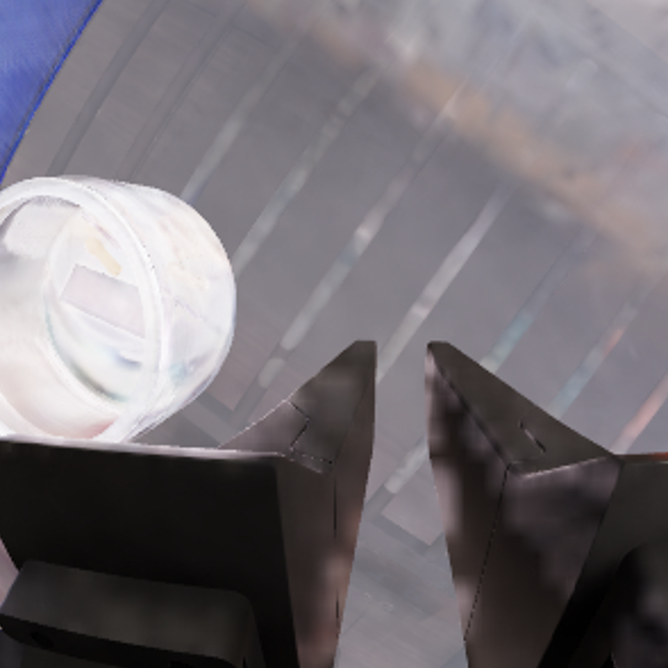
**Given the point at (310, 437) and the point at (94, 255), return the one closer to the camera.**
the point at (310, 437)

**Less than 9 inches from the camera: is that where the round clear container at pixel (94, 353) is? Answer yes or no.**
yes

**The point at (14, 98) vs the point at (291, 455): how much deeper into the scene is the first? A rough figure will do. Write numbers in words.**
four inches

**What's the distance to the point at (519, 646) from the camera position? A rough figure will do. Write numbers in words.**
two inches

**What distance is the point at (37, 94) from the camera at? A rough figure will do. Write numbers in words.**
six inches

